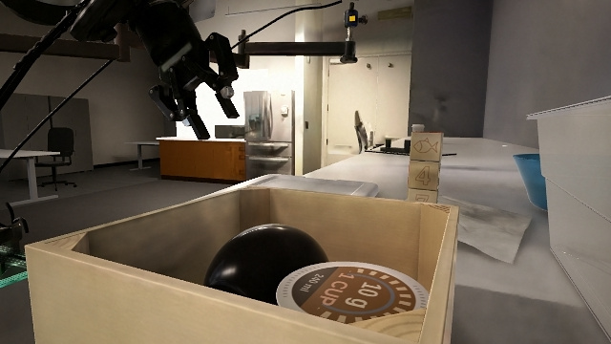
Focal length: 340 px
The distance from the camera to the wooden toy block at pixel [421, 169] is 35.4 cm.
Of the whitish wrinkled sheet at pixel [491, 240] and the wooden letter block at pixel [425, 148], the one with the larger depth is the wooden letter block.
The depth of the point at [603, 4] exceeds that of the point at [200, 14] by 58.9 cm.
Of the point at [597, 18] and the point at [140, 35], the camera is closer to the point at [140, 35].
